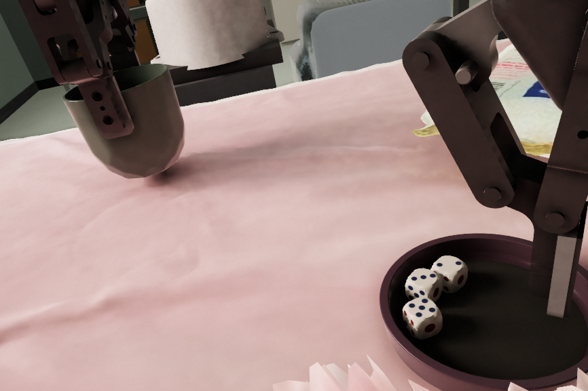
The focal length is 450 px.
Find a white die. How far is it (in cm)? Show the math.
Pixel: (421, 311)
Opposite edges: (414, 298), (431, 336)
Size in the image = sqrt((431 - 414)**2 + (336 - 298)**2) = 42 px
Real size ~ 1.6 cm
Distance = focal length * real size / size in the image = 450 * 1.6 / 42 = 17.1 cm
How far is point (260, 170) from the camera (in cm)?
33.7
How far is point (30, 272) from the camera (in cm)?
27.8
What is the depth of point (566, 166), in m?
0.123
